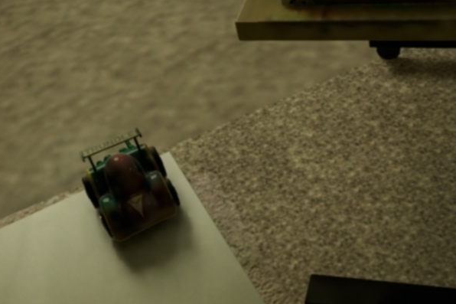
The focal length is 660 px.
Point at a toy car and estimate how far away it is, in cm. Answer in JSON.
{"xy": [128, 174], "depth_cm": 51.0}
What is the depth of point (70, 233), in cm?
53.7
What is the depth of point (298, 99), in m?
1.79
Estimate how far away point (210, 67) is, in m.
1.98
